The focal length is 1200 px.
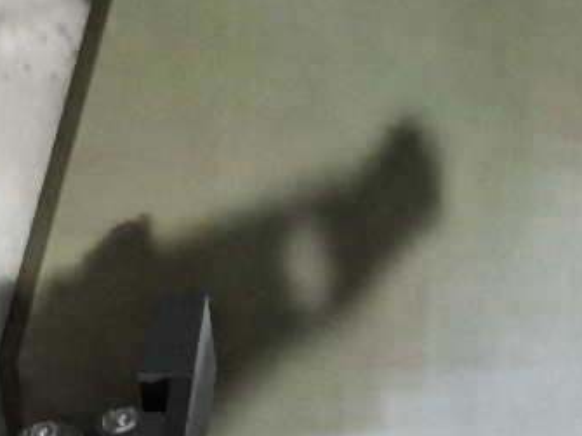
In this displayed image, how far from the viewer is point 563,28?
0.298 metres

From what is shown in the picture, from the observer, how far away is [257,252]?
0.232 metres

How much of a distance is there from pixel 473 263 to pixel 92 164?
10.3cm

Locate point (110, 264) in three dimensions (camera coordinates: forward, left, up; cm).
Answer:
(20.9, 3.1, -0.8)

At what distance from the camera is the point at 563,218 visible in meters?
0.298

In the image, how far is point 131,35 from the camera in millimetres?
212

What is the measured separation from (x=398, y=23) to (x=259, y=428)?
91mm

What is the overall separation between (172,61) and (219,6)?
0.016 metres

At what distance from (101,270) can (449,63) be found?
10.1cm

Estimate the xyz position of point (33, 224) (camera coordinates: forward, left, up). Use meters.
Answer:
(0.207, 0.044, -0.001)

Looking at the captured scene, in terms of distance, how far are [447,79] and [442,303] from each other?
5.0 centimetres

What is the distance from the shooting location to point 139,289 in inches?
8.40

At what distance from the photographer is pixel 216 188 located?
0.737ft

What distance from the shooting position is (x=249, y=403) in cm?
23.0

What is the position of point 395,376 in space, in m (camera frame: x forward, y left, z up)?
(0.257, -0.022, -0.033)

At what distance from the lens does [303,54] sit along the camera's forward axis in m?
0.239

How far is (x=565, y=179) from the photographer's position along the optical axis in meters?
0.298
